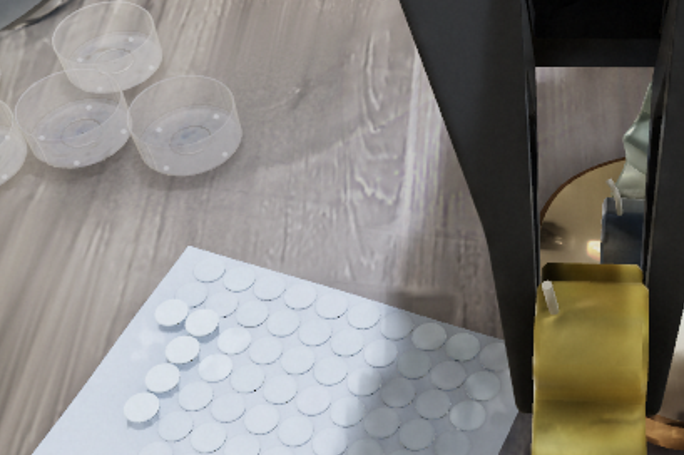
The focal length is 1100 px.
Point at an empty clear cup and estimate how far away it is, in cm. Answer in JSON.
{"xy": [107, 49], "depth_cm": 42.1}
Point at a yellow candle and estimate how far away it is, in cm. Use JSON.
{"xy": [572, 412], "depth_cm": 18.3}
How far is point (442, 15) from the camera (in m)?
0.18
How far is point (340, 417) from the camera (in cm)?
31.7
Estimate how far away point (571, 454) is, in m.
0.18
